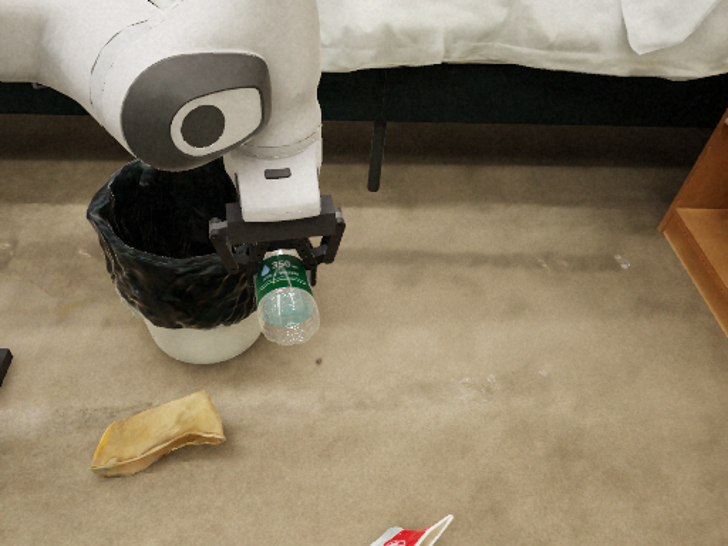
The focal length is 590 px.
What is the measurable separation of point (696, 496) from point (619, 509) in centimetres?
12.7

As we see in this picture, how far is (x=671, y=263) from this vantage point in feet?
4.099

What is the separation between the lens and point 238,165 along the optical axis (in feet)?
1.590

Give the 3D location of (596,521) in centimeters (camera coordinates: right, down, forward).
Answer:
(33.2, 35.4, 84.8)

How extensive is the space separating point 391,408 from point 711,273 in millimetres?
695

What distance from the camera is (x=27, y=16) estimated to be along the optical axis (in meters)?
0.412

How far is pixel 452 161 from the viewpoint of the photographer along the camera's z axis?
144.9 centimetres

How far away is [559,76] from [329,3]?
47.7cm

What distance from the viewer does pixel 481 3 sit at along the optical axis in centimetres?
98.0

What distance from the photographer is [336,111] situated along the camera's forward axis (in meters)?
1.159

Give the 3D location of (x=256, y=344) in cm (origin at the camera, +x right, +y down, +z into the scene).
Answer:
(-18.4, 12.3, 101.7)

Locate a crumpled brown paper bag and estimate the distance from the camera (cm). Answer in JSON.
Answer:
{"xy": [113, 458], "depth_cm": 81.8}

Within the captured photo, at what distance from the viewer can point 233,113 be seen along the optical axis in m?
0.414

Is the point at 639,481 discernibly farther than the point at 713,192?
No

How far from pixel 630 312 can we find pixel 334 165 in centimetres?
71.4

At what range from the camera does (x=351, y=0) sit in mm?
942

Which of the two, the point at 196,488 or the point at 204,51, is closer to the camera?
the point at 204,51

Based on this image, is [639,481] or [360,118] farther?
[360,118]
